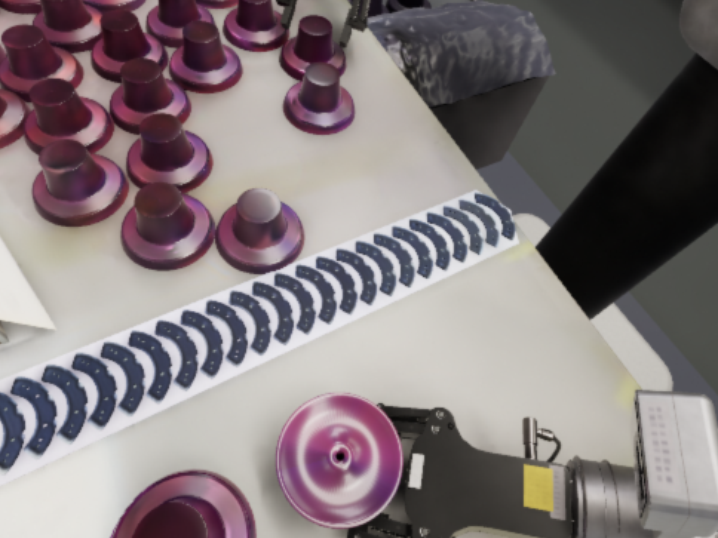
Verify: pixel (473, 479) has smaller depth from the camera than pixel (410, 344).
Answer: yes
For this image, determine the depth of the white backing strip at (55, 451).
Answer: ~33.5 cm
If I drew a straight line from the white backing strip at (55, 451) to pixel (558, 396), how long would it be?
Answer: ~37.3 cm
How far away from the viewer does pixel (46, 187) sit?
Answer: ~41.9 cm
